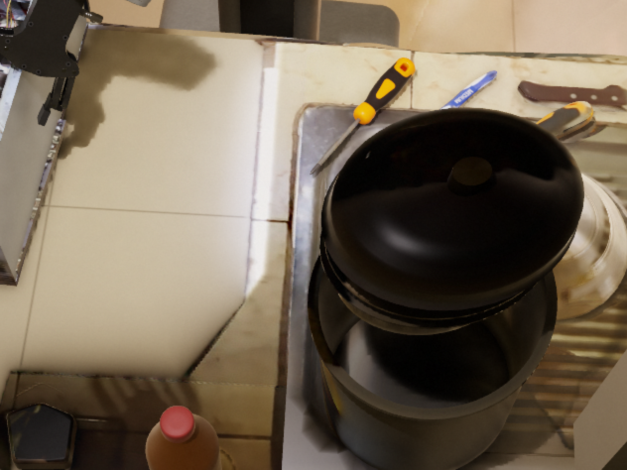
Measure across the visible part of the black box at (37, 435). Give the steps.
Physical size ~ 6.4 cm
Edge pixels: (9, 435), (75, 435)
Size in the image = 75 - 9 = 66 px
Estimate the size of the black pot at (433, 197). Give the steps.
Physical size ~ 23.7 cm
Edge pixels: (321, 262), (580, 171)
Size in the image = sqrt((580 - 321)**2 + (262 - 171)**2) = 275 px
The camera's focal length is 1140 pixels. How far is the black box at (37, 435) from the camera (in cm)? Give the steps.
Depth = focal length * physical size / size in the image = 1140 * 6.4 / 66 = 110.5 cm
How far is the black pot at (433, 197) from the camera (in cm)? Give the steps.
Depth = focal length * physical size / size in the image = 1140 * 23.7 / 275 = 98.2 cm
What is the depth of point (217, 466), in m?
1.087
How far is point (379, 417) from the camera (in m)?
1.067
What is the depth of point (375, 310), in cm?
99.7
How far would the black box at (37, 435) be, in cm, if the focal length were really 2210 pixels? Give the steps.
Depth = focal length * physical size / size in the image = 2210 * 6.4 / 66 = 214.3 cm
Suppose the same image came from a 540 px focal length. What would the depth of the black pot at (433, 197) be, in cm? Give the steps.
Depth = focal length * physical size / size in the image = 540 * 23.7 / 275 = 46.5 cm
